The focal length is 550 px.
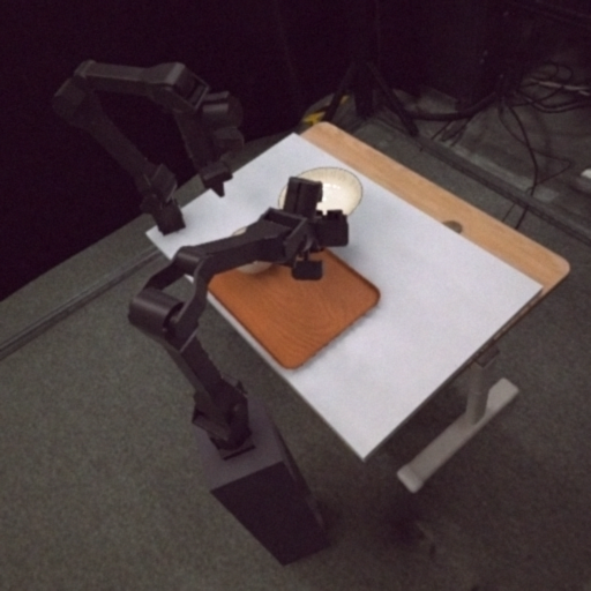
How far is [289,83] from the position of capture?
241.0cm

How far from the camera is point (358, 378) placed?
1.05m

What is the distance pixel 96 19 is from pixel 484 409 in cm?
171.9

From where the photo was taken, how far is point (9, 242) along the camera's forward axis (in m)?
2.12

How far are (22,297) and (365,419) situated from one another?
1.78 meters

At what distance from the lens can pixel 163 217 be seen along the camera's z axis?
4.395ft

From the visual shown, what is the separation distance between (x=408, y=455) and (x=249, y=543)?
50.6cm

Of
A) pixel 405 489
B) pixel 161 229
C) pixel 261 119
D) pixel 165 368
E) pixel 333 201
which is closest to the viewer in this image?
pixel 333 201

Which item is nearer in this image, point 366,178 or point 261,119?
point 366,178

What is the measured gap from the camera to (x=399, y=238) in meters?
1.23

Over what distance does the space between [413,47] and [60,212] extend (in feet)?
5.53

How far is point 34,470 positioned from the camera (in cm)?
178.1

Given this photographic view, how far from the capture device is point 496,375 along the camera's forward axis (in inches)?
66.37

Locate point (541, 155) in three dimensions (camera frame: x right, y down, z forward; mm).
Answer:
(979, -557, 2200)

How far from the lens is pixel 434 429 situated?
1621 millimetres

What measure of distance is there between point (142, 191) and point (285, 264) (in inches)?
19.57

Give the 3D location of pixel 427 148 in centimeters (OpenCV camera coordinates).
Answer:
(55.0, -61.2, 230.4)

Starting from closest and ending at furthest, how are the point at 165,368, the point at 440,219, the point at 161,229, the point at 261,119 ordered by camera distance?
1. the point at 440,219
2. the point at 161,229
3. the point at 165,368
4. the point at 261,119

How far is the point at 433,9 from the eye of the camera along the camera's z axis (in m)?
2.27

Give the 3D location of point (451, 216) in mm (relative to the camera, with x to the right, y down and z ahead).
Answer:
(359, -182, 1272)

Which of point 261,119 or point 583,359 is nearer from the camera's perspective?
point 583,359

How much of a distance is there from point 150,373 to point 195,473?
1.367 ft

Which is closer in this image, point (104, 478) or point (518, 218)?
point (104, 478)
